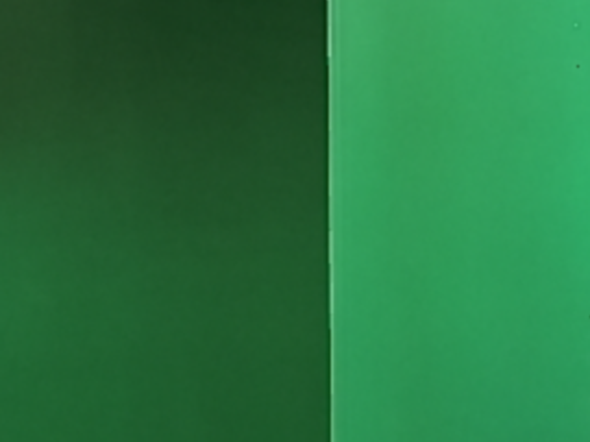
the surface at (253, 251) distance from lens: 20.4 centimeters
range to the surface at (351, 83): 8.3 centimeters
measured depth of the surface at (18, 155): 21.7 centimeters
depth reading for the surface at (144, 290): 20.6 centimeters
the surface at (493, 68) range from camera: 8.1 centimeters
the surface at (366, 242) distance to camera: 8.1 centimeters
